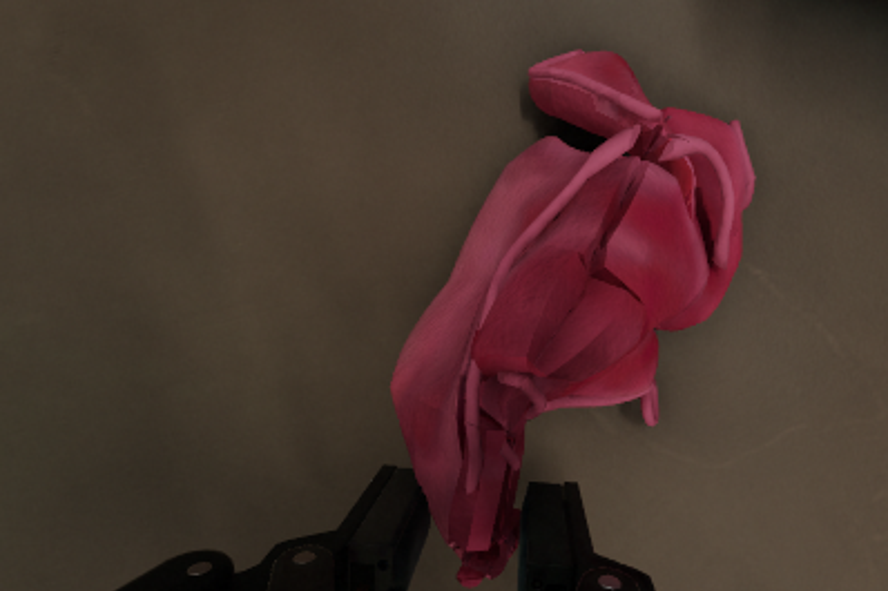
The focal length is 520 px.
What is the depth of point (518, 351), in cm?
12.8
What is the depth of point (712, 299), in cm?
16.9
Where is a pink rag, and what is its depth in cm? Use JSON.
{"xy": [543, 311], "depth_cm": 12.9}
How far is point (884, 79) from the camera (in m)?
0.20
